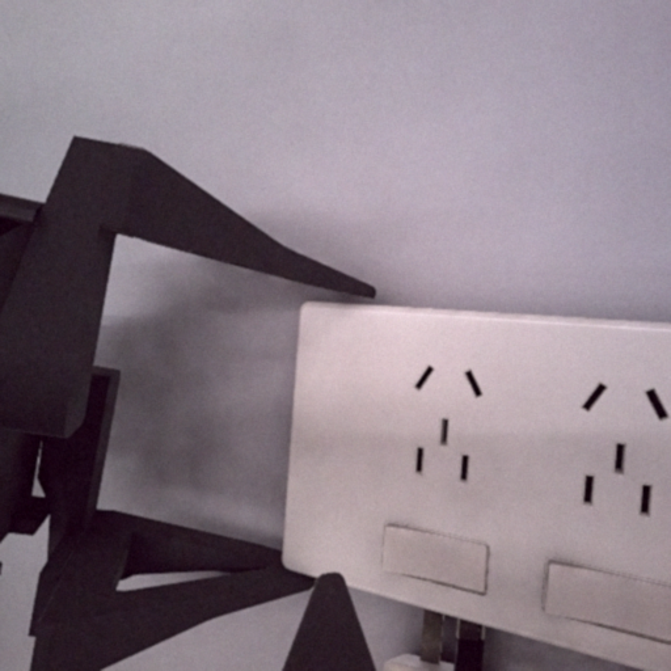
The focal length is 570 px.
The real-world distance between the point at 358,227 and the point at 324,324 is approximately 4.2 centimeters.
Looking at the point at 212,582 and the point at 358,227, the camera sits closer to the point at 212,582.
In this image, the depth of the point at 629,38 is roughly 16.2 centimeters.
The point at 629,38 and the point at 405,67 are 6.7 centimeters apart.
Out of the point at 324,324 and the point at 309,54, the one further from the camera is the point at 309,54.
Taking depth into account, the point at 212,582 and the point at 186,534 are 3.2 centimeters apart.
